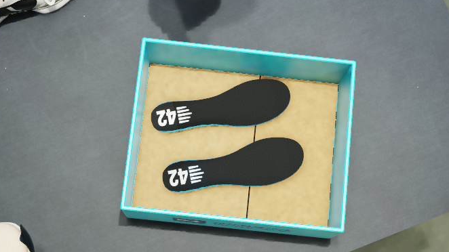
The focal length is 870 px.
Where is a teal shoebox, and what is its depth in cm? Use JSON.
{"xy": [327, 89], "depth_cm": 162.5}
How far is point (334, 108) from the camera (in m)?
1.62
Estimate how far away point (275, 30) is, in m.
1.65
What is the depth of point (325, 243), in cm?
156.9
